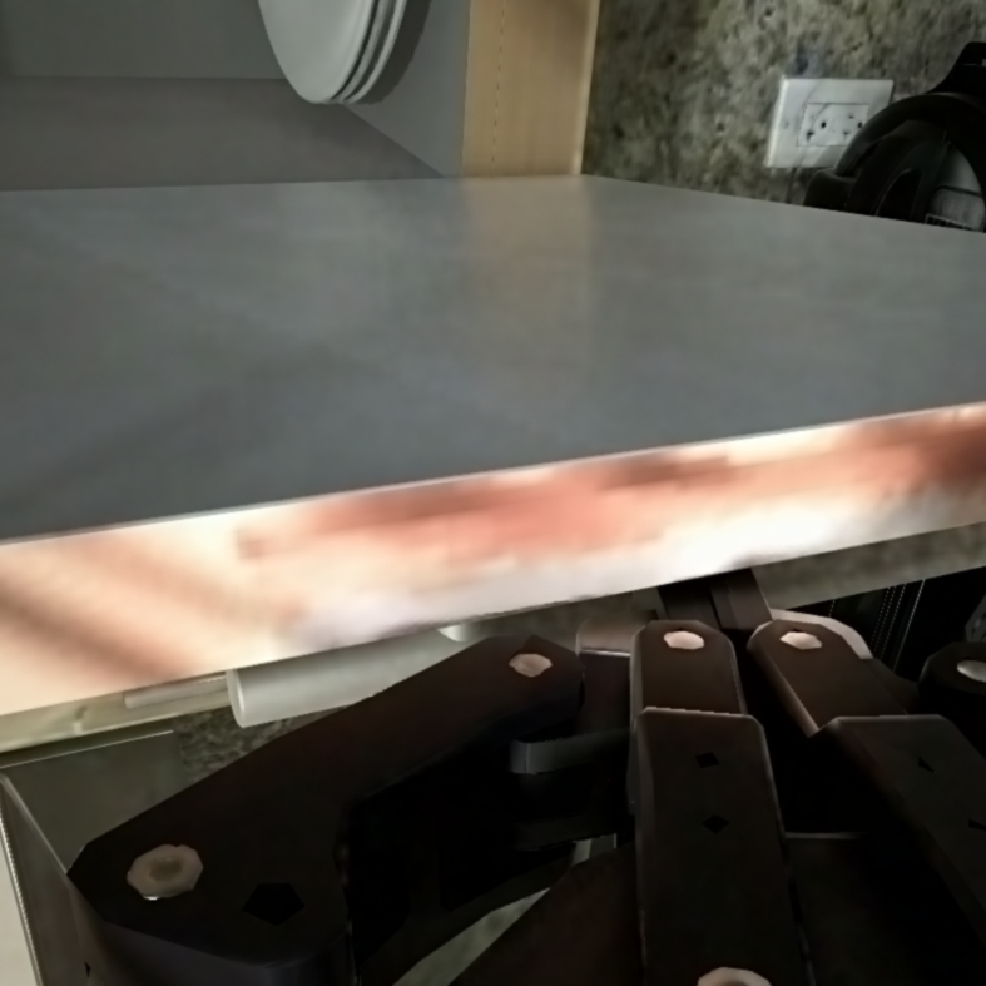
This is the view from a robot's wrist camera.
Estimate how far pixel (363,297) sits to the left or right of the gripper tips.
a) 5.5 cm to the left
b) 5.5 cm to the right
a
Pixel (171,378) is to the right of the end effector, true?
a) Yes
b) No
b
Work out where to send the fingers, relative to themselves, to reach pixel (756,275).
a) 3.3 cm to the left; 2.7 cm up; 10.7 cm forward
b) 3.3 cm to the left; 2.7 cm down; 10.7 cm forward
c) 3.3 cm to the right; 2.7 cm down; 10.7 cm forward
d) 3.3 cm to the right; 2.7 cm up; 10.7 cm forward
d
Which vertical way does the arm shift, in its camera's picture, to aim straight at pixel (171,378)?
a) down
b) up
b
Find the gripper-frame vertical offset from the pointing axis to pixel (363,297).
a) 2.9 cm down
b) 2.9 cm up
b
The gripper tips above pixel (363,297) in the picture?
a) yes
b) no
b
